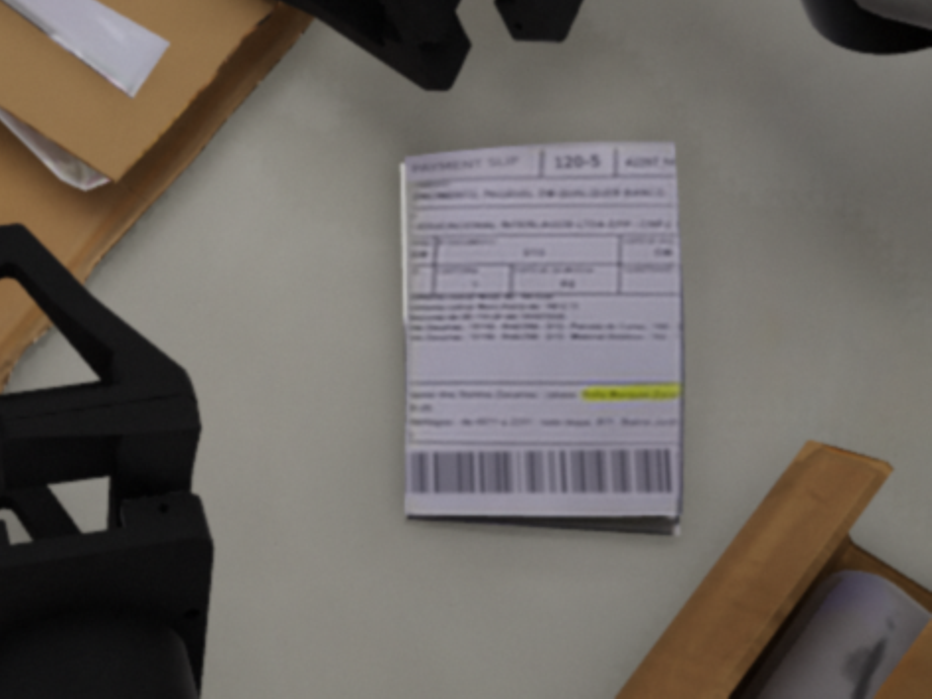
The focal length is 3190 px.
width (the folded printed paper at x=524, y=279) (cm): 7.9
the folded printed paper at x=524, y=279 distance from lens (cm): 91.4
